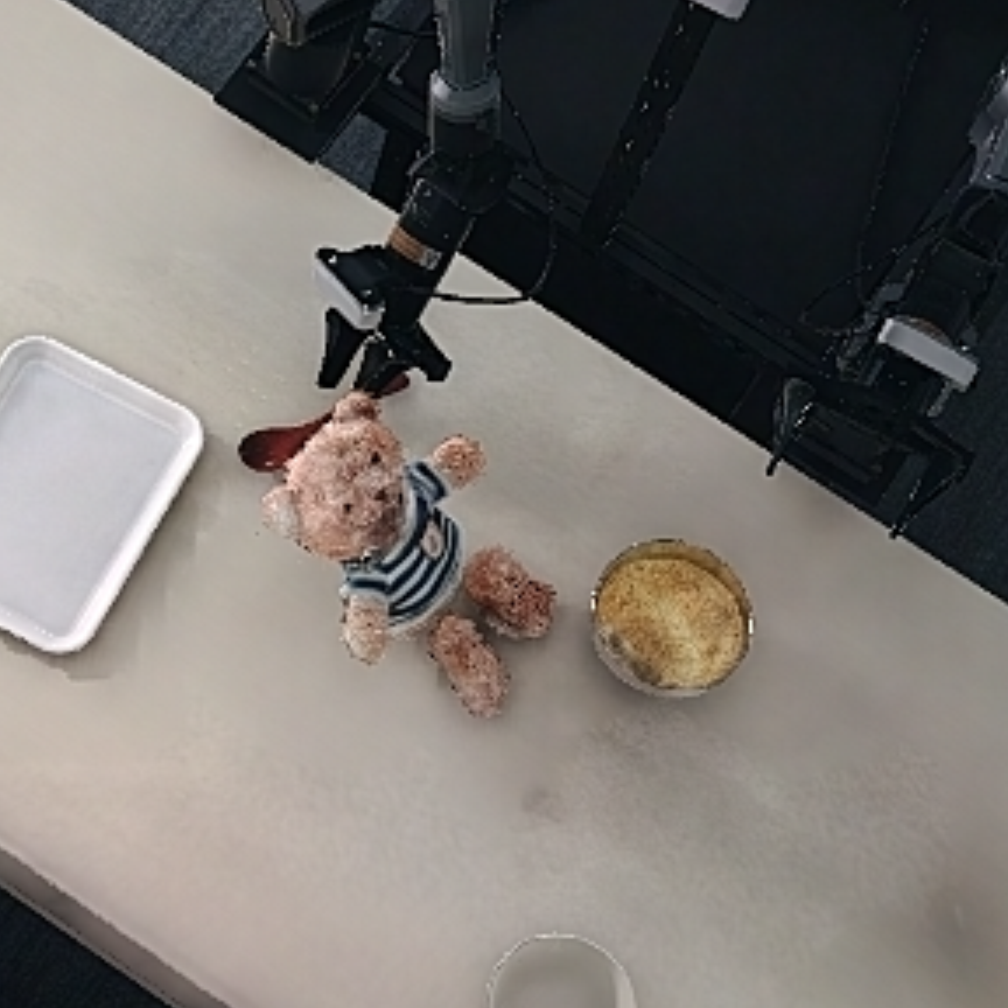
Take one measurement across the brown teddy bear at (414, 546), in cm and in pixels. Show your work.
Actual size: about 21.0 cm
Edge pixels: (350, 657), (475, 443)
Size in the image = sqrt((475 - 350)^2 + (657 - 443)^2) = 248 px
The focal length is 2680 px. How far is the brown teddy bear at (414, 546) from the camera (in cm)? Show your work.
Depth = focal length * actual size / size in the image = 2680 * 21.0 / 248 = 226.9 cm
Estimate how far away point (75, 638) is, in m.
2.268
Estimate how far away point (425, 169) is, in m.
2.249
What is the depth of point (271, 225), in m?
2.444
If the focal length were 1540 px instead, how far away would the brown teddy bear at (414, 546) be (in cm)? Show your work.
Depth = focal length * actual size / size in the image = 1540 * 21.0 / 248 = 130.4 cm
